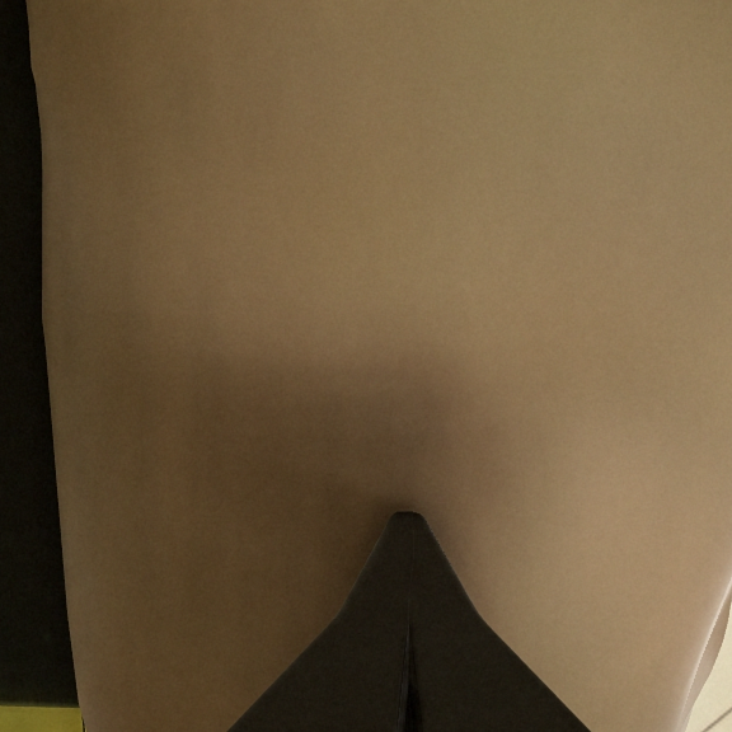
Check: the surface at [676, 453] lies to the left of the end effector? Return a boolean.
False
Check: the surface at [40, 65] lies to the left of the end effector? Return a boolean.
True
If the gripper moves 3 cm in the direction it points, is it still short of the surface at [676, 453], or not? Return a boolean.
False
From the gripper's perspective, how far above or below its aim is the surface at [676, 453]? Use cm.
The up/down offset of the surface at [676, 453] from the tool axis, in the gripper's frame, is 0.7 cm up.
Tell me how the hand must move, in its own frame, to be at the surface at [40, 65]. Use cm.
The TCP reaches the surface at [40, 65] after a tool-frame translation of 7.7 cm left, 5.9 cm up and 8.0 cm forward.
